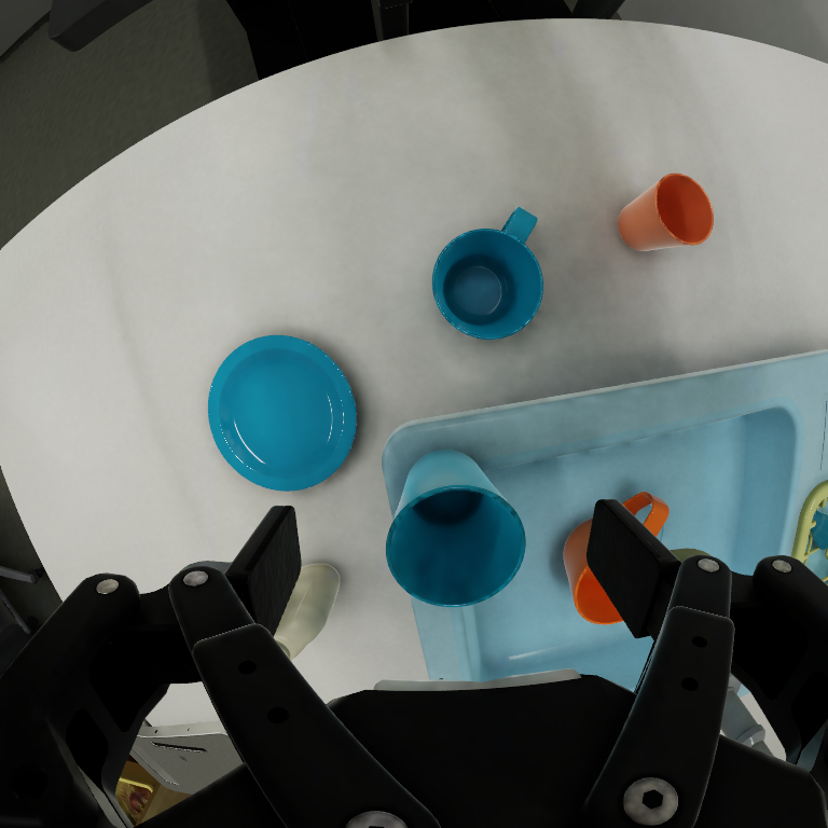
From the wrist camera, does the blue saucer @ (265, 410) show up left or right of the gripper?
left

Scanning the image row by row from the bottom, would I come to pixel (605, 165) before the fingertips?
No.

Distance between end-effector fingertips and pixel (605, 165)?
Estimated at 24.3 centimetres.

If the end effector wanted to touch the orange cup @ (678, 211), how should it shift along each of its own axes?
15.1 centimetres to the right, 13.4 centimetres up and 10.5 centimetres forward, gripper frame.

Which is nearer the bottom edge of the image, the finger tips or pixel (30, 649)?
Pixel (30, 649) is closer to the bottom edge than the finger tips.

